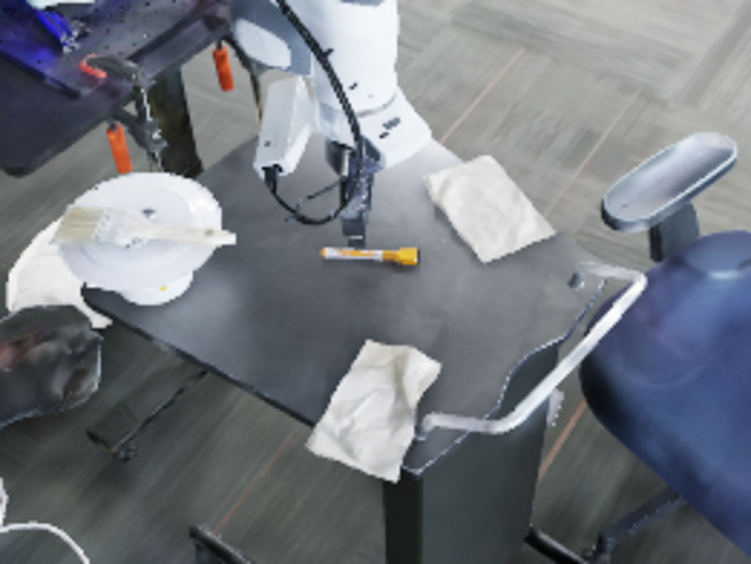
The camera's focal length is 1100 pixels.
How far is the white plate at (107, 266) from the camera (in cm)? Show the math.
Physical size ~ 14.9 cm
Opposite edges: (66, 264), (197, 264)
Size in the image = 197 - 66 = 131 px
Distance from the camera = focal length * physical size / size in the image = 1100 * 14.9 / 131 = 125.1 cm
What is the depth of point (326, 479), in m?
1.971
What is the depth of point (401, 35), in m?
2.774
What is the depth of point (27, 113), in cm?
141.9
